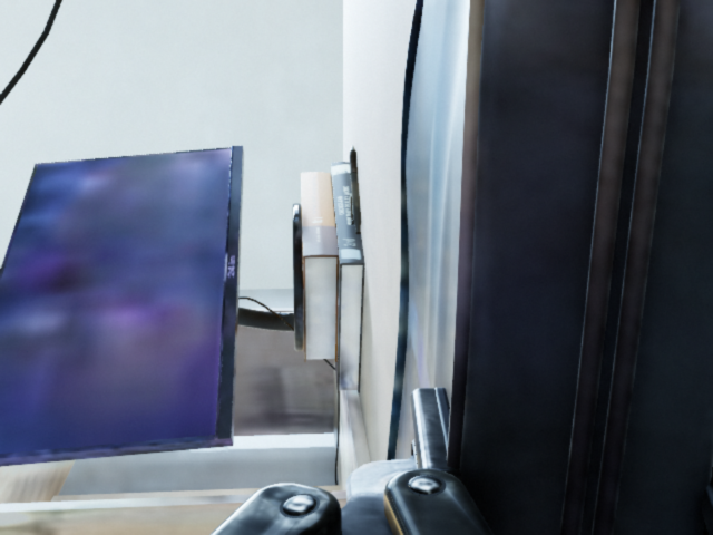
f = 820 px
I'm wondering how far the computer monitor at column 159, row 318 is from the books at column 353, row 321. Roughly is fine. 24 centimetres.
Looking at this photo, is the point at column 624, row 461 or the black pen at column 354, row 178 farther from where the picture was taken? The black pen at column 354, row 178.
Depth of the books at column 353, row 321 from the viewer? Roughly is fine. 102 centimetres.
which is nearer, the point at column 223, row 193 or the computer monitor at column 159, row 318 The computer monitor at column 159, row 318.
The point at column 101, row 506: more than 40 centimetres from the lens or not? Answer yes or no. Yes.
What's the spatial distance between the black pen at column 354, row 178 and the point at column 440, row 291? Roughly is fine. 88 centimetres.
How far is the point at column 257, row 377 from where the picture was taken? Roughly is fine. 146 centimetres.
